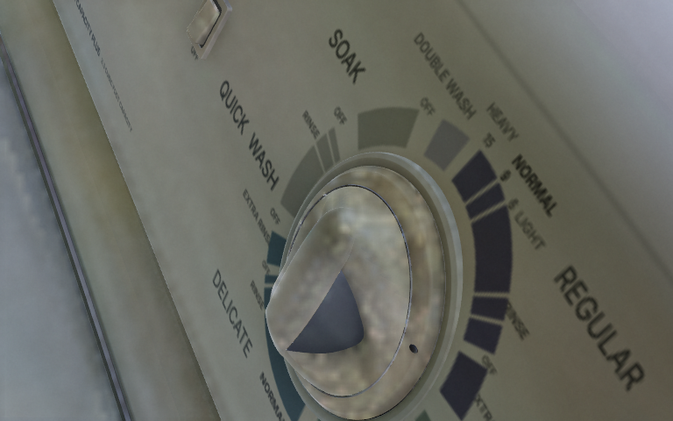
1. What's the distance from my viewpoint to the point at (x=335, y=367)?
[A] 6.1 centimetres
[B] 28.1 centimetres
[C] 13.2 centimetres
[D] 2.9 centimetres
[B]
2. Less than 80 centimetres from the camera: is that where the washer rocker switch at (x=211, y=16) is?
[A] Yes
[B] No
[A]
3. Given the point at (x=196, y=88) and the large washer dial at (x=380, y=335), return the one closer to the camera.
[A] the point at (x=196, y=88)
[B] the large washer dial at (x=380, y=335)
[B]
4. What's the distance to the point at (x=133, y=345) from the camera position?
[A] 39.7 centimetres
[B] 24.2 centimetres
[C] 14.7 centimetres
[D] 9.0 centimetres
[A]
5. depth of the point at (x=5, y=313) relative to the point at (x=526, y=335), how much more
[A] 15.9 centimetres
[B] 52.3 centimetres
[C] 28.9 centimetres
[D] 8.8 centimetres
[A]
6. Camera-to-point at (x=384, y=417) range?
[A] 6.3 centimetres
[B] 27.6 centimetres
[C] 13.2 centimetres
[B]
7. What's the depth to the point at (x=648, y=410)?
[A] 45.0 centimetres
[B] 22.1 centimetres
[C] 10.9 centimetres
[B]
